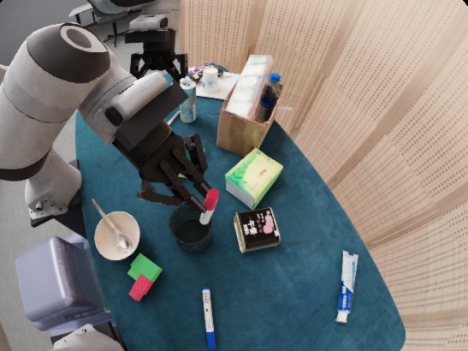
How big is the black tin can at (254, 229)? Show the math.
True size: about 10.0 cm
Edges: (236, 233), (276, 225)
Size in the image = sqrt((276 - 236)^2 + (233 - 225)^2) = 41 px
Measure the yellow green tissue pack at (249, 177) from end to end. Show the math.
True size: about 14.0 cm
Edges: (236, 196), (266, 155)
Size in the image = sqrt((266 - 236)^2 + (196 - 155)^2) = 51 px
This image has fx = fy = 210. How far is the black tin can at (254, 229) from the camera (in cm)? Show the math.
Distance from the camera = focal length * true size / size in the image = 210 * 10.0 / 41 = 51.2 cm
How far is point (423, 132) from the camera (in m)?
0.62
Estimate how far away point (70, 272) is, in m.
0.43
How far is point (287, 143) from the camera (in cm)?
67.4
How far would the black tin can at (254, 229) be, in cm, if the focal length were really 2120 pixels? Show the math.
Distance from the camera = focal length * true size / size in the image = 2120 * 10.0 / 41 = 517.1 cm
